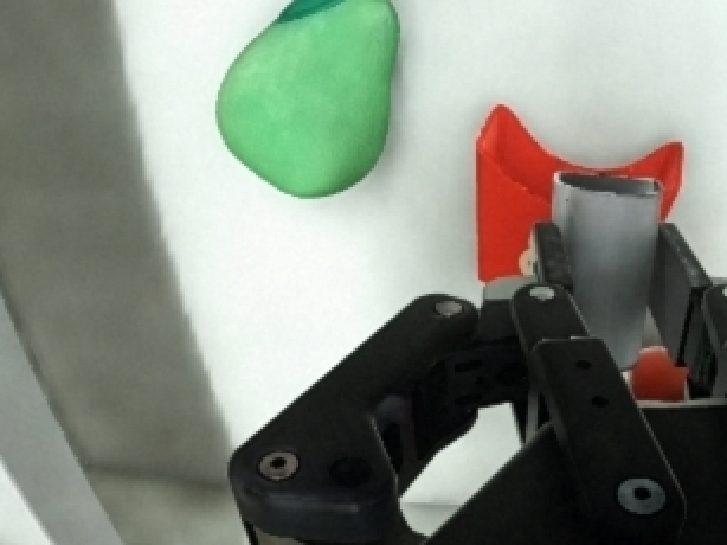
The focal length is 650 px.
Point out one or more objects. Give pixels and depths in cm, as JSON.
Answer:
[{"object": "green pear", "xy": [297, 93], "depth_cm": 20.5}]

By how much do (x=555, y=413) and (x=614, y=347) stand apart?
82mm

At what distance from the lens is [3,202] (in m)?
0.340

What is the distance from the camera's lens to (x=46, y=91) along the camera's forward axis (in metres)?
0.297

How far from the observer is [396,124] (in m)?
0.257

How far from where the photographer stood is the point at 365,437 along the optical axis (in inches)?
3.50

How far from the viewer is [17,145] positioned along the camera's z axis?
318 millimetres

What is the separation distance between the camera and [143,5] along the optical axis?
0.861 ft

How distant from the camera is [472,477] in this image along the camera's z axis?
338mm

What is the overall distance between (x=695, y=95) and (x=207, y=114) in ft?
0.674

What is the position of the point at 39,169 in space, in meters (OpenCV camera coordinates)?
(-0.178, -0.054, 0.321)

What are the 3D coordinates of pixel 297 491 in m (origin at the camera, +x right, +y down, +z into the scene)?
(-0.009, 0.028, 0.081)

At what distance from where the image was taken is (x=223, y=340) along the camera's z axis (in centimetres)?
33.7

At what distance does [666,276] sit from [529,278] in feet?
0.118

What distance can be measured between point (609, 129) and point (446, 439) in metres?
0.164
